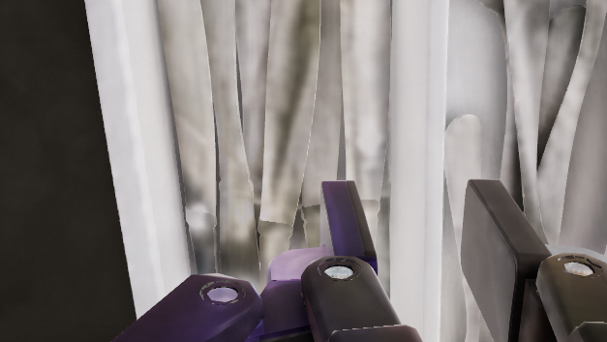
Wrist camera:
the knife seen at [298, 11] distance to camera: 248 mm
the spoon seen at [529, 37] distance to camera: 259 mm
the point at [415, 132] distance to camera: 249 mm
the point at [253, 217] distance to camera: 284 mm
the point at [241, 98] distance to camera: 275 mm
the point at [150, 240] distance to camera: 248 mm
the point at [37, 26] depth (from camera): 265 mm
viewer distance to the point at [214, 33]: 256 mm
